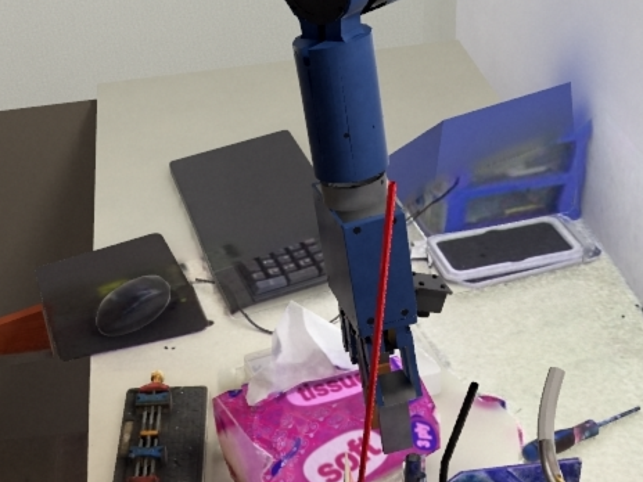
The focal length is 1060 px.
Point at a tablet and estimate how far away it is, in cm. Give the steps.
Position in the image: (530, 244)
Edge pixels: (432, 267), (577, 238)
Size in pixels = √((577 - 432)² + (267 - 238)²) = 148 px
True size ≈ 18.4 cm
Depth = focal length · true size / size in pixels = 1060 · 18.4 / 148 = 131.8 cm
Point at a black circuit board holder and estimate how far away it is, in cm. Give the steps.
Position in the image: (158, 453)
Edge pixels: (119, 435), (206, 448)
Size in pixels = √((206 - 119)² + (448 - 435)²) = 88 px
True size ≈ 9.6 cm
Depth = focal length · true size / size in pixels = 1060 · 9.6 / 88 = 115.6 cm
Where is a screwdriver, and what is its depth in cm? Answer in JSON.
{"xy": [564, 443], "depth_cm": 102.9}
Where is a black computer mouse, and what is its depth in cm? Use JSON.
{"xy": [137, 309], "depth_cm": 127.8}
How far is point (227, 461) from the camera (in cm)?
100.4
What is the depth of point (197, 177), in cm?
154.2
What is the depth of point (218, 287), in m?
1.33
